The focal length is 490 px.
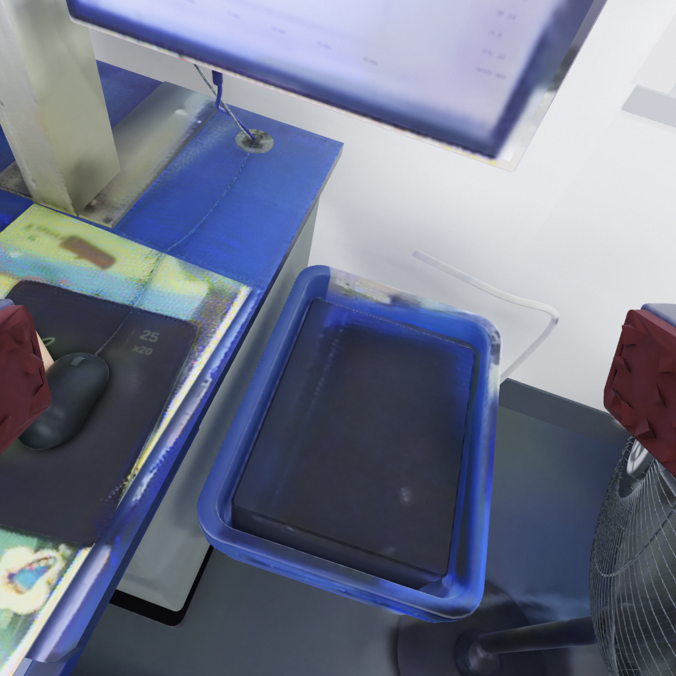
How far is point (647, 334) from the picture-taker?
0.223 feet

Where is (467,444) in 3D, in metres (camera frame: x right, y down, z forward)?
(0.186, 0.153, 0.703)

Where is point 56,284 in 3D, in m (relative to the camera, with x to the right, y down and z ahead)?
(-0.312, -0.059, 0.540)

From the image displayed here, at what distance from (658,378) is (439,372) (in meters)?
0.685

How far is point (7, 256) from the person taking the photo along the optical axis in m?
0.550

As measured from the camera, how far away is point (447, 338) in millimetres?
815

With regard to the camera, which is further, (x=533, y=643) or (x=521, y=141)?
(x=533, y=643)

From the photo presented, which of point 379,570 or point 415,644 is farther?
point 415,644

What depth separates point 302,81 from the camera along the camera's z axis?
430 mm

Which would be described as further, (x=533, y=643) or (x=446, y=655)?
(x=446, y=655)

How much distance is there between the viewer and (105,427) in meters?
0.457

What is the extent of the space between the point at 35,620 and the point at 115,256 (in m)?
0.374

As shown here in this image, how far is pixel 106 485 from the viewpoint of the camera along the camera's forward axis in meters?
0.429

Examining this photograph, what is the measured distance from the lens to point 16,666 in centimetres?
35.1

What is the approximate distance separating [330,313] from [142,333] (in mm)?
318

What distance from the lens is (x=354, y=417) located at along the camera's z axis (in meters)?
0.672

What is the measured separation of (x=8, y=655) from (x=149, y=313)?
31.8 centimetres
